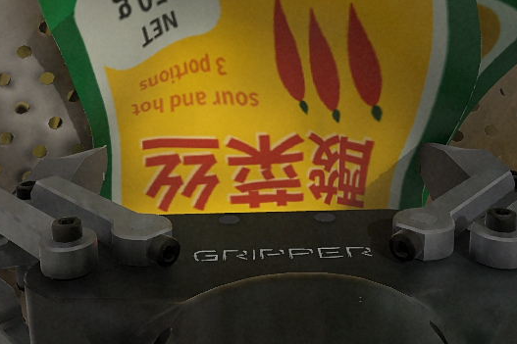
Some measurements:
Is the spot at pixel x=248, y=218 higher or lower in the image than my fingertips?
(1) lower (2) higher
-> 1
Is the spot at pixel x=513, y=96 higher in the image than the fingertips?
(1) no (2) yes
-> 2
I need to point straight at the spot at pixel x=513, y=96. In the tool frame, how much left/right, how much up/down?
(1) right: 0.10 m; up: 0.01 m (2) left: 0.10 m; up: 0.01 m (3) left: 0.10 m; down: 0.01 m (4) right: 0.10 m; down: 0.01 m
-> 1
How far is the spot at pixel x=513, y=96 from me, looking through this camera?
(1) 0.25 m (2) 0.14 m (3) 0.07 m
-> 1
